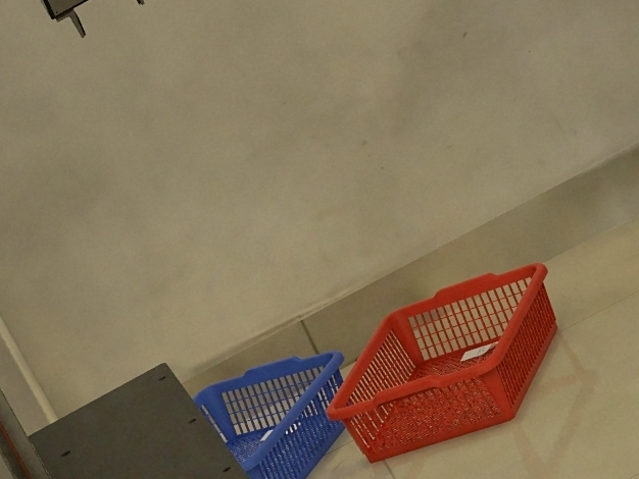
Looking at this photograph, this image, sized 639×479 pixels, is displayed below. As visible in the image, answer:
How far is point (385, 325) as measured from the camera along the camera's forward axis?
3941mm

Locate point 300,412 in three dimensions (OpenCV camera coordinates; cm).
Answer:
(-2.7, 24.3, 378.3)

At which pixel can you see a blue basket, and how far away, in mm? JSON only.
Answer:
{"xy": [255, 462], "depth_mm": 3671}

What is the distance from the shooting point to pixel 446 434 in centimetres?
367.2

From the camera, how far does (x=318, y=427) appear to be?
384.3 cm

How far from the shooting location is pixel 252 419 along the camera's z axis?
158.82 inches

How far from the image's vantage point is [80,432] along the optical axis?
10.376ft

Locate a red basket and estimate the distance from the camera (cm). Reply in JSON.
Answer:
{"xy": [506, 368], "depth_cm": 365.5}

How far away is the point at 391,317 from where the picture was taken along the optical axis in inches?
155.98

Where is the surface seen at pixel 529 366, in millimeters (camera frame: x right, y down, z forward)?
(290, 176, 3730)

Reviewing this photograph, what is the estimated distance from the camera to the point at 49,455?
123.53 inches

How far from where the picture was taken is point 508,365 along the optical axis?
381.3 centimetres
